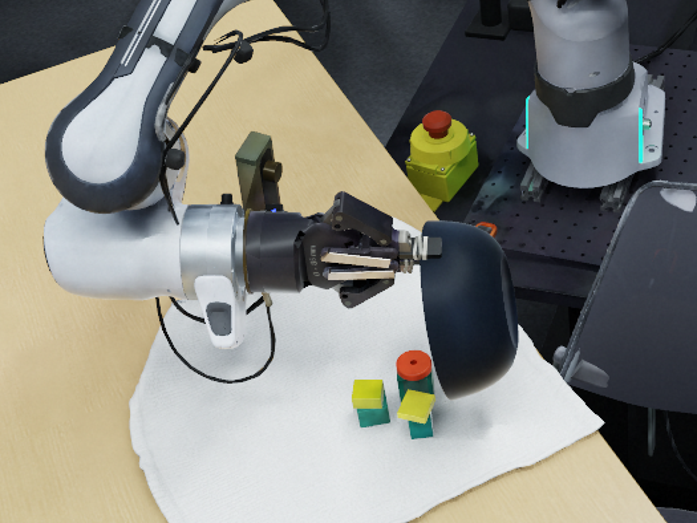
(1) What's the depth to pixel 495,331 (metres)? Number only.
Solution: 1.19
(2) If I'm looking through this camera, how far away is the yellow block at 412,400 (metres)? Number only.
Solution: 1.31
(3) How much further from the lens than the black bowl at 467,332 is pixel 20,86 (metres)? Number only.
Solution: 0.75
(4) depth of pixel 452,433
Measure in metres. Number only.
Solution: 1.33
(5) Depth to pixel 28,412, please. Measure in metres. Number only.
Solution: 1.44
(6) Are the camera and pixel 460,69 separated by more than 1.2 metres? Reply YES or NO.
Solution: YES.
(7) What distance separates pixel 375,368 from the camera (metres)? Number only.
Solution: 1.41
